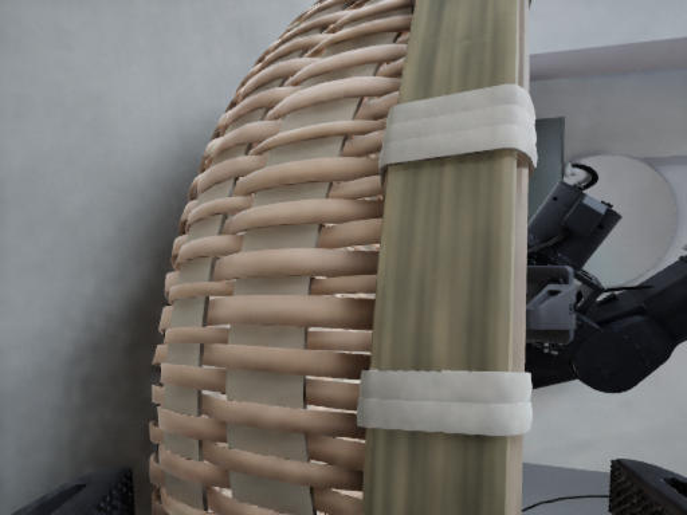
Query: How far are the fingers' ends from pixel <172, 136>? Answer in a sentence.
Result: The distance separating pixel <172, 136> from the fingertips is 10.5 cm.
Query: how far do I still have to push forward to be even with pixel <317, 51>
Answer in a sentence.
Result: The remaining forward travel before the fingers are even with pixel <317, 51> is 0.6 cm.
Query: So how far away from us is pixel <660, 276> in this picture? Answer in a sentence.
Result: Pixel <660, 276> appears at a camera distance of 40.8 cm.
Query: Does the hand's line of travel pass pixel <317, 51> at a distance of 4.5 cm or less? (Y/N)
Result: N
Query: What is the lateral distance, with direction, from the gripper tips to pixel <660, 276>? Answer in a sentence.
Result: The lateral offset of pixel <660, 276> from the gripper fingertips is 24.2 cm right.
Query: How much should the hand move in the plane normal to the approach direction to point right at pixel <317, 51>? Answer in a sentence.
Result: The in-plane displacement from the gripper axis to pixel <317, 51> amounts to 0.9 cm left and 7.8 cm up.
